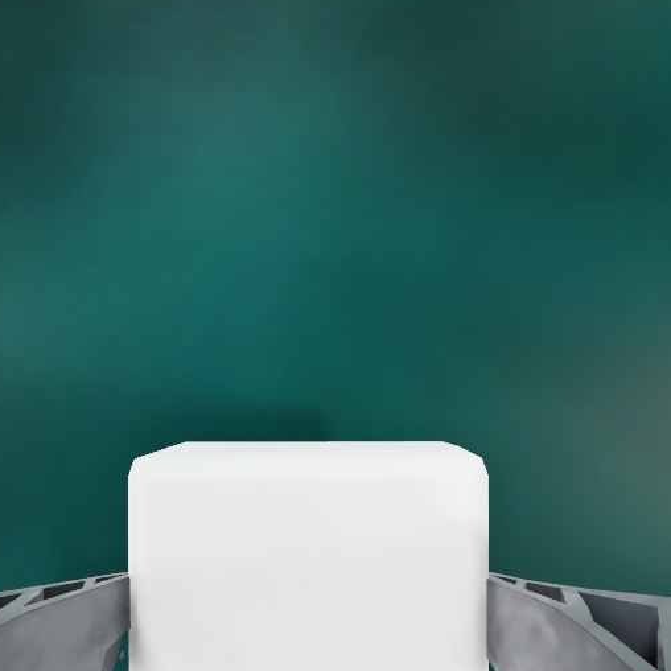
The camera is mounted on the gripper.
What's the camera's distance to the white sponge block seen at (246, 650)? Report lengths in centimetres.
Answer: 6.6 centimetres
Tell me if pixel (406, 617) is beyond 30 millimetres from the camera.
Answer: yes
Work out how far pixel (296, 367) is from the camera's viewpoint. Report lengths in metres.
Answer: 0.121 metres
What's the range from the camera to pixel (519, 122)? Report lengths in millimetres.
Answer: 128 millimetres
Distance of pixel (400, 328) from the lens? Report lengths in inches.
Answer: 4.8 inches
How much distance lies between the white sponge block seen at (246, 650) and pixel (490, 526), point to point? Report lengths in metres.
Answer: 0.074 metres
